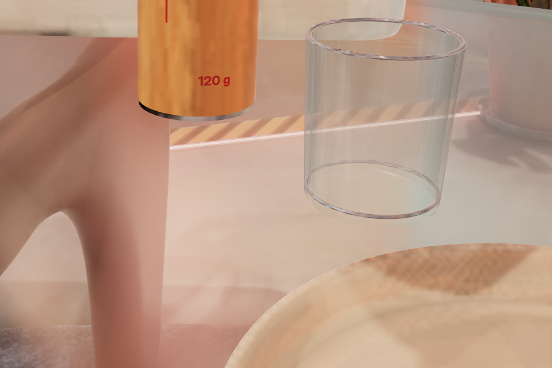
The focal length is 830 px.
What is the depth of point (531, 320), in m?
0.259
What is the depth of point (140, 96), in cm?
45.4
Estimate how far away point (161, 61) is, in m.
0.431
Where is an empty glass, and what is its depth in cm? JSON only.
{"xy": [364, 114], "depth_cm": 30.9}
